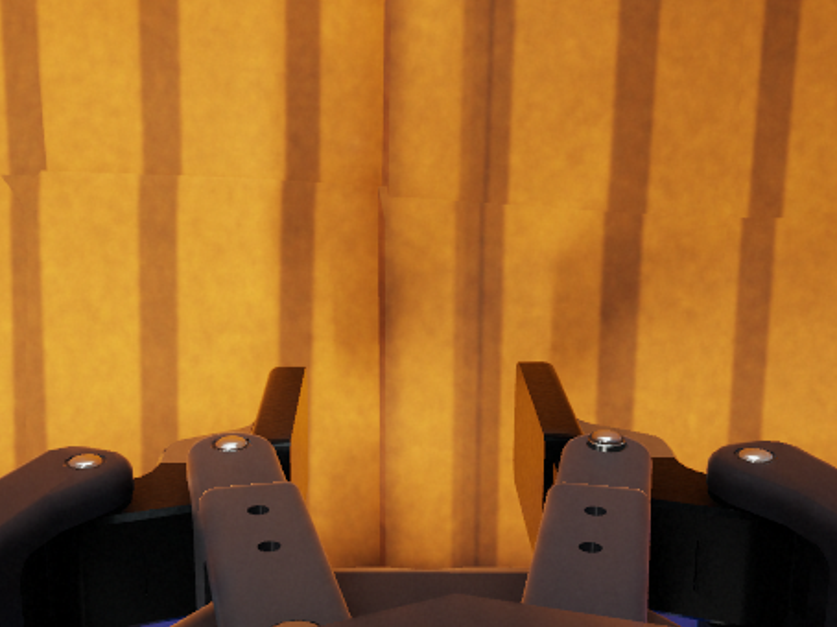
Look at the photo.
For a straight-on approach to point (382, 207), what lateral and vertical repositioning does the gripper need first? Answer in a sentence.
The end effector points straight at point (382, 207) after shifting 5 mm left and 33 mm up.
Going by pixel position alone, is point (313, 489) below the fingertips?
Yes.
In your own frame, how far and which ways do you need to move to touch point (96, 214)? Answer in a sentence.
The move that takes the tool tip to point (96, 214), in its own frame, is 58 mm left, 31 mm up and 25 mm forward.
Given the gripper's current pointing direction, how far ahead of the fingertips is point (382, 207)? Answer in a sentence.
The approach-axis offset between the TCP and point (382, 207) is 23 mm.
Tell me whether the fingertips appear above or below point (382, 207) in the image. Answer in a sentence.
The fingertips appear below point (382, 207) in the image.
